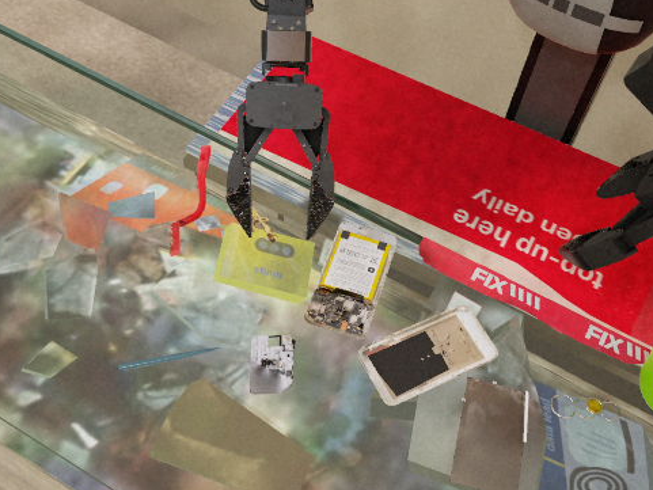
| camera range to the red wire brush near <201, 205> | 105 cm |
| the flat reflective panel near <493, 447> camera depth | 91 cm |
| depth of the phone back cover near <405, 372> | 95 cm |
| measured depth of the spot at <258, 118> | 86 cm |
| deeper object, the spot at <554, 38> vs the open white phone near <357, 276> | the spot at <554, 38> |
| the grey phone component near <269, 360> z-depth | 94 cm |
